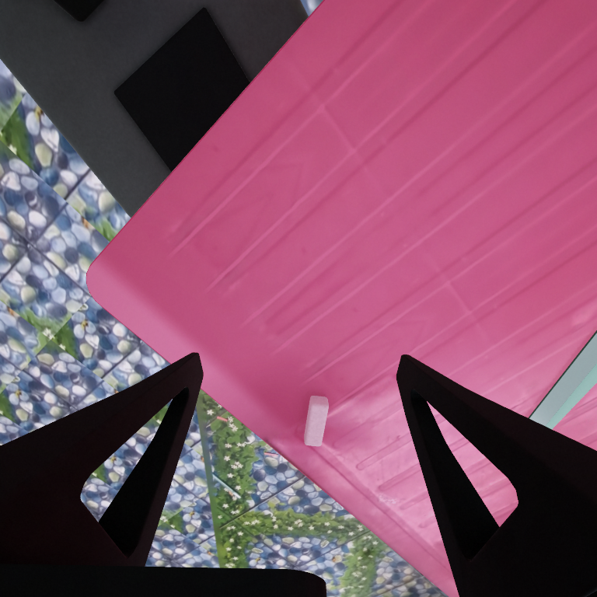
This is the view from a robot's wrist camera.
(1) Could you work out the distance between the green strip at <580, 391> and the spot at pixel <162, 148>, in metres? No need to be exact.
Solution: My estimate is 0.65 metres.
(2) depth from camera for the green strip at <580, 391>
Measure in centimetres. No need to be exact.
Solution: About 24 centimetres.
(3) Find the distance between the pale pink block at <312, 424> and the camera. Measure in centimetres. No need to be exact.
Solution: 24 centimetres from the camera.
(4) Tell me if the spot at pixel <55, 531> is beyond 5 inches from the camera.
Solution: No
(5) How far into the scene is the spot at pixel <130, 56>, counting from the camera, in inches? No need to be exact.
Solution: I'd estimate 16 inches.
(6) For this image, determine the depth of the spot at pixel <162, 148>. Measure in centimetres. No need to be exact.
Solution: That's 44 centimetres.
